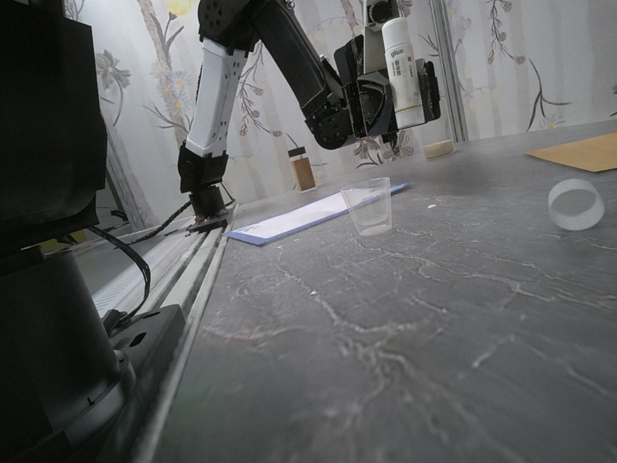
Can you measure the small clear cup at pixel (x=360, y=202) to the spice jar at pixel (x=297, y=163) (millimetres)? -> Estimated: 555 millimeters.
Seen from the camera, which is farther off, the spice jar at pixel (x=297, y=163) or the tan envelope at pixel (x=591, y=160)? -> That would be the spice jar.
Find how much deeper the white letter at pixel (x=253, y=234) is than the white glue stick at pixel (x=399, y=52) in this image. Report lengths in millimetres. -> The white letter at pixel (x=253, y=234) is farther by 150 millimeters.
How far does the spot at (x=235, y=158) lie from the point of view of this shot (millimetres)? -> Looks like 1024 millimeters.
What's the distance to the small clear cup at pixel (x=360, y=202) from the camera position (millimetres)? -> I'd say 298 millimeters.
